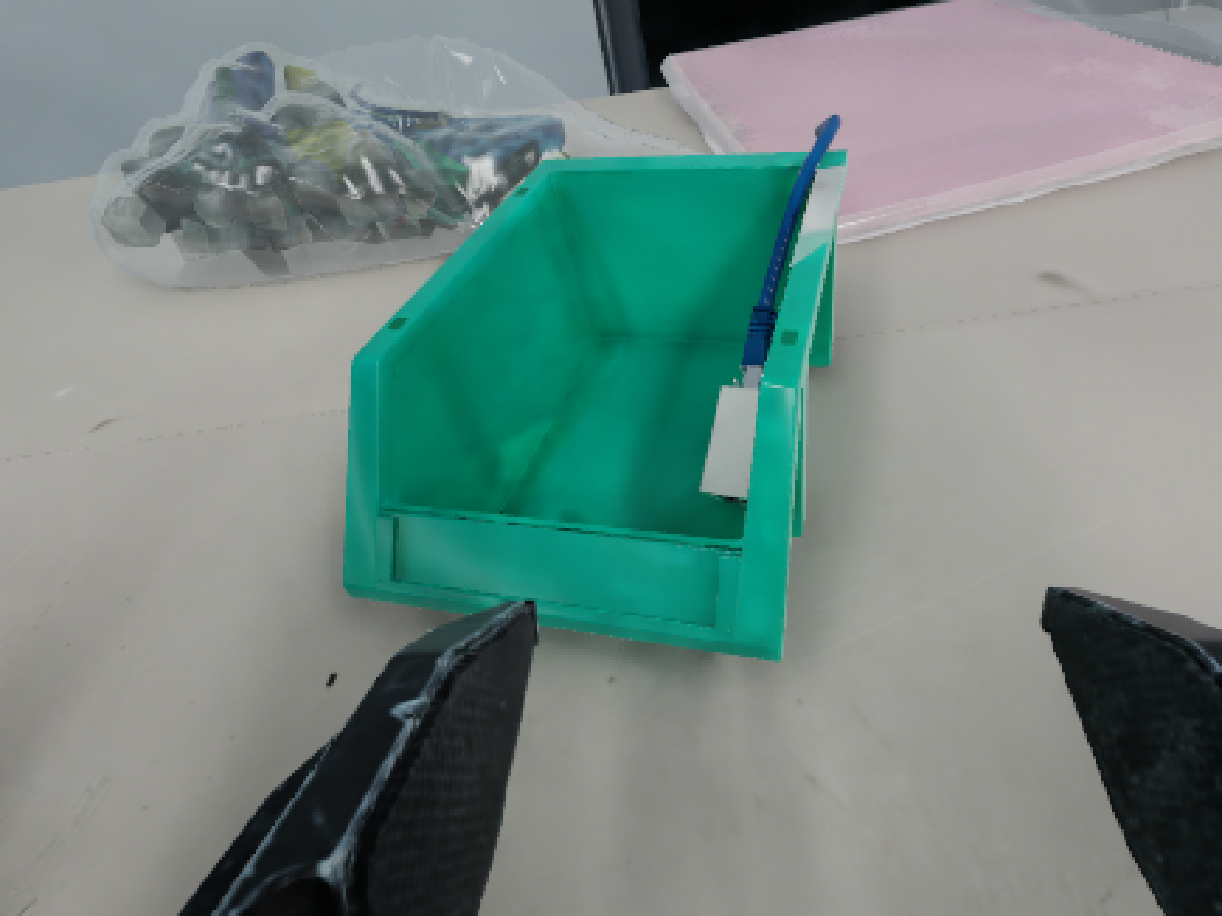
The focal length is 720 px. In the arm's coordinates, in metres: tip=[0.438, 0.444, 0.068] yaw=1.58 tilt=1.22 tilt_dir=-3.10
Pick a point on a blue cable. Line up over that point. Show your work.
Blue cable: at (754, 355)
Where the gripper would land: (797, 841)
Error right in the image ≈ -0.001 m
Error up in the image ≈ 0.129 m
Image right, in the arm's axes = (cos(yaw), sin(yaw)) = (cos(1.58), sin(1.58)) = (-0.009, 1.000)
Image up, in the arm's axes = (-sin(yaw), cos(yaw)) = (-1.000, -0.009)
Move = error right · image right + error up · image up = -0.001 · (-0.009, 1.000) + 0.129 · (-1.000, -0.009) = (-0.129, -0.002) m
Goal = tip + move = (0.438, 0.444) + (-0.129, -0.002) = (0.309, 0.442) m
Length of the move = √((-0.129)² + (-0.002)²) = 0.129 m
Lined up to begin with (within 0.02 m)? 0.129 ≥ 0.02, so no
